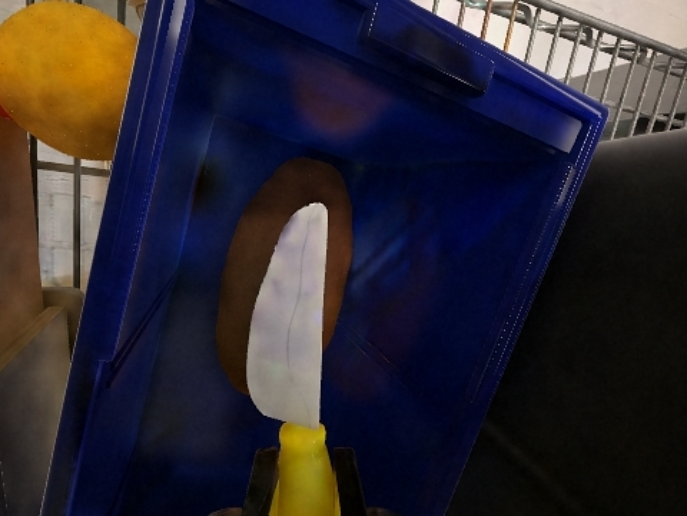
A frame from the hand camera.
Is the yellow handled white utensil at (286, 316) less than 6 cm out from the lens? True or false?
False.
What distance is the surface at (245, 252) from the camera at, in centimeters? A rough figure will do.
18
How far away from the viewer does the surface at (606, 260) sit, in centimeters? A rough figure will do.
11
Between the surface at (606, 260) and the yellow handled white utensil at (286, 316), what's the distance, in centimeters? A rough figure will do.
10
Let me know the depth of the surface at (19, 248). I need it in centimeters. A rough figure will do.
15
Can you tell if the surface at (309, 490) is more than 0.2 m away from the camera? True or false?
False.
